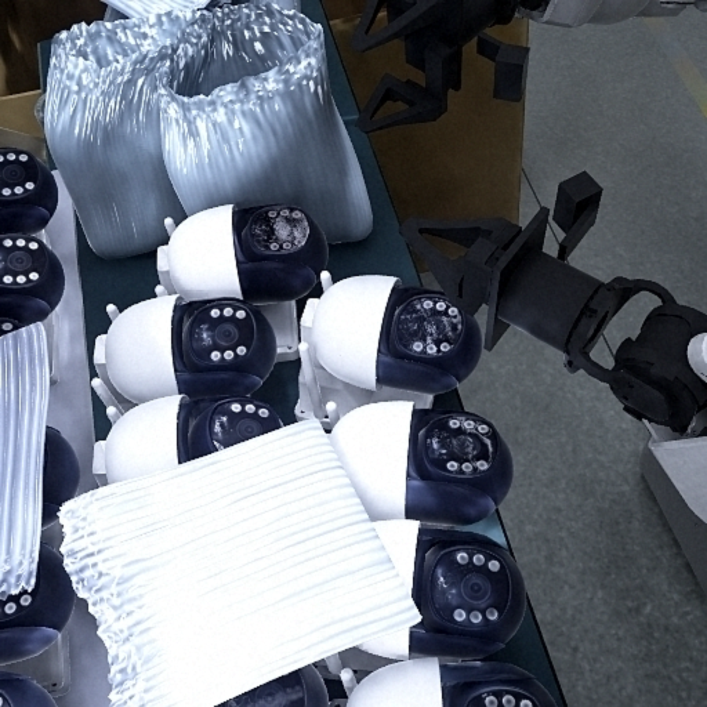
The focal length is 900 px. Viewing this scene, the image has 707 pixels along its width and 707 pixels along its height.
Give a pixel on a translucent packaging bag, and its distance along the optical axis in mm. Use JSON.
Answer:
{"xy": [269, 107], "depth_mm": 913}

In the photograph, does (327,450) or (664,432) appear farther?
(327,450)

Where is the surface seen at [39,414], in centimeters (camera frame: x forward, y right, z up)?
(78.5, -27.3, -5.3)

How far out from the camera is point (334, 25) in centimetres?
147.2

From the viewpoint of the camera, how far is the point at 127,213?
1.09 metres

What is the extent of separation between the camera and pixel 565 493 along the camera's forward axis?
1.78 metres

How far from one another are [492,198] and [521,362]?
35.8cm

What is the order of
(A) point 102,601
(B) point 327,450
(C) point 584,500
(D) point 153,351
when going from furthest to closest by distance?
(C) point 584,500 > (D) point 153,351 > (B) point 327,450 > (A) point 102,601

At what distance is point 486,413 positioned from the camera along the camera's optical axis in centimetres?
189.1

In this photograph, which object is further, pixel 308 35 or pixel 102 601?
pixel 308 35

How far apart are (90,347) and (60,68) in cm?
32.3

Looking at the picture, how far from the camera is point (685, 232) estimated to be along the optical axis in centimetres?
210.1

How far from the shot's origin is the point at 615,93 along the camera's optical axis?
2.36m

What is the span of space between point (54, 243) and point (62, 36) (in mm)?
261

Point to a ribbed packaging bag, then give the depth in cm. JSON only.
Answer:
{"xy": [290, 562], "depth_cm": 70.4}

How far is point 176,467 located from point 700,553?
3.727 ft

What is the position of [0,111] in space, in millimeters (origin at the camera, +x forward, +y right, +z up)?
(1736, -677, 465)

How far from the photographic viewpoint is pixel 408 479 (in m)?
0.78

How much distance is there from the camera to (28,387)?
0.80 meters
